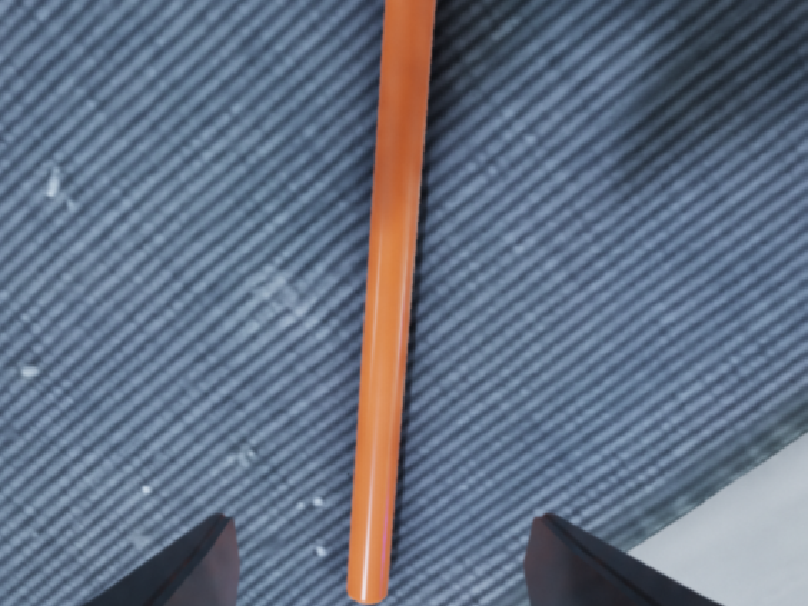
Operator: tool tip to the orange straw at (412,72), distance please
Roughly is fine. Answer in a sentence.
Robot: The separation between the fingertips and the orange straw measures 7 cm.
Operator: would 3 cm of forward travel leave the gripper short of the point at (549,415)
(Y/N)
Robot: Y
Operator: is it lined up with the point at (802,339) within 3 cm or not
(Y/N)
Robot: N
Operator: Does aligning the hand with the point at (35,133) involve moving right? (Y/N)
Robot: N
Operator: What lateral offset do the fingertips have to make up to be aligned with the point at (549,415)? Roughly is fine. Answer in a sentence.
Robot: I need to move sideways to line up with the point at (549,415), and the move is 3 cm right.
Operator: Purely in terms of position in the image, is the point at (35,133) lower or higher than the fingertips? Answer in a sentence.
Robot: The point at (35,133) is higher in the image.
